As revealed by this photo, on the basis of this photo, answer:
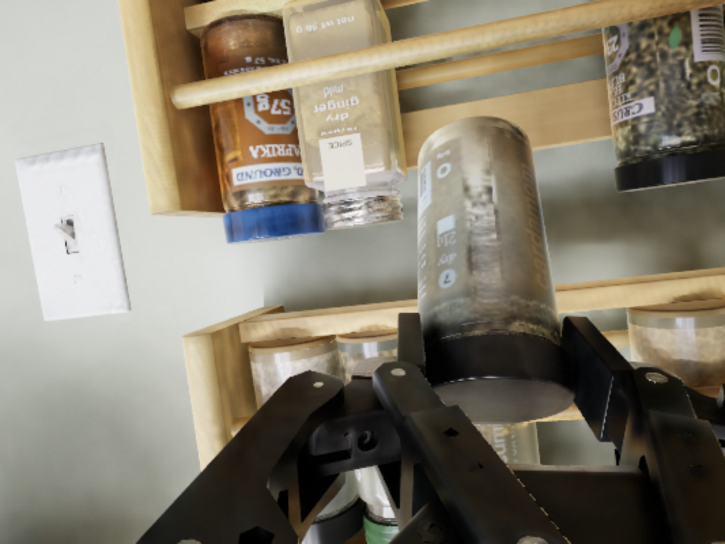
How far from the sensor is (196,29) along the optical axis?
0.249 metres

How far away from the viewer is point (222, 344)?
245 mm

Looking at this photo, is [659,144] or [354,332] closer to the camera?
[659,144]

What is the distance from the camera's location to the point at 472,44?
0.199 metres

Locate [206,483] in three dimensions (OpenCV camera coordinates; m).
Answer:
(-0.026, 0.035, 0.085)

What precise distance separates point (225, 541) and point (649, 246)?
270 mm

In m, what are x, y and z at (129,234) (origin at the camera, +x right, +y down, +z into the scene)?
(-0.154, -0.025, 0.341)

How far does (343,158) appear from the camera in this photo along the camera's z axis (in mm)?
230

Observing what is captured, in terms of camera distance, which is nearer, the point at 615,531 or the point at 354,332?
the point at 615,531

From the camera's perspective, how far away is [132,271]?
0.343 meters

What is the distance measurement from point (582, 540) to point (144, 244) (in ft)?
1.062

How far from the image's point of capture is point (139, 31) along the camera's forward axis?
0.718 feet

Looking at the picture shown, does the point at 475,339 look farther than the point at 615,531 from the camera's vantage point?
Yes

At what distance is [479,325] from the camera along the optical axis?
14.8cm

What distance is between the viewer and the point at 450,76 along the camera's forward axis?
0.266 meters

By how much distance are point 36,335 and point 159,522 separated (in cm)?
35.0

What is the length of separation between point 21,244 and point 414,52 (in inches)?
12.22
